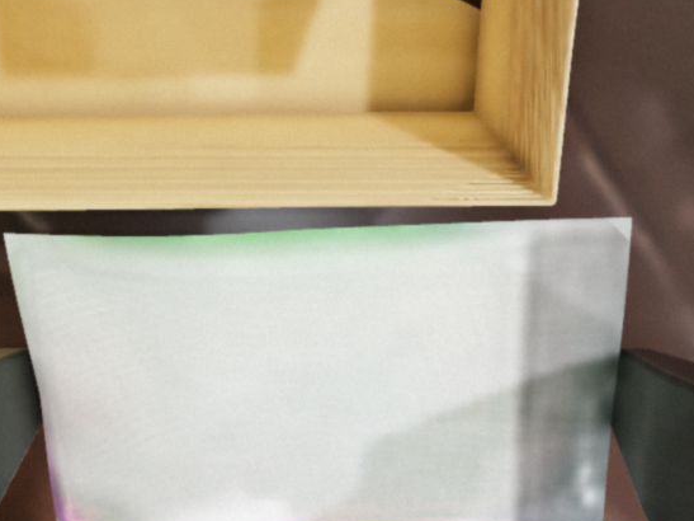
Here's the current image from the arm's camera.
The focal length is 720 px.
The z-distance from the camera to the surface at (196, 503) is 9.6 cm.
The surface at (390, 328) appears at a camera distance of 8.6 cm.
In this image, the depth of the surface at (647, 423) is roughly 8.1 cm.
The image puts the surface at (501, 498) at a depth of 9.9 cm.
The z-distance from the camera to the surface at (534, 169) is 10.6 cm.
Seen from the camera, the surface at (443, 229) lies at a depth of 8.4 cm.
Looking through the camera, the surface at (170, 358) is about 8.7 cm away.
